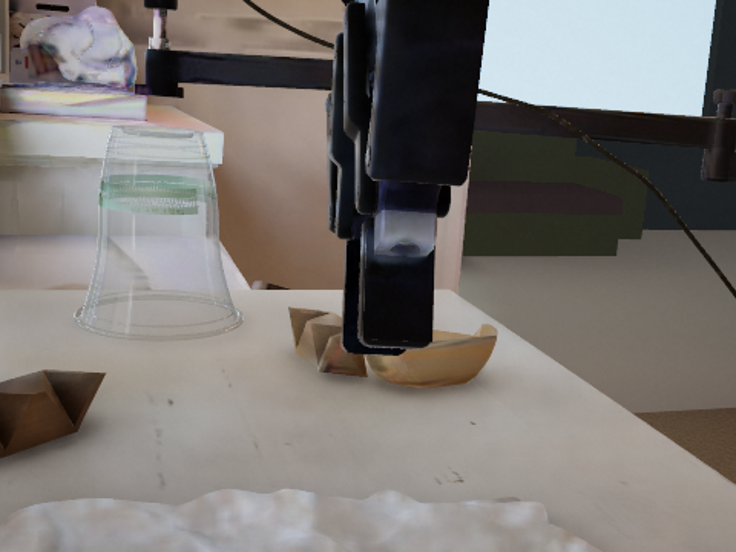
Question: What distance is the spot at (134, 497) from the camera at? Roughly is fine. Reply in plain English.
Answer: 35 centimeters from the camera.

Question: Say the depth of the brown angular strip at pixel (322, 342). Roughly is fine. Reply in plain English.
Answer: It's about 50 centimeters away.

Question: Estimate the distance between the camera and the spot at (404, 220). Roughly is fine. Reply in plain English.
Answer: About 28 centimeters from the camera.

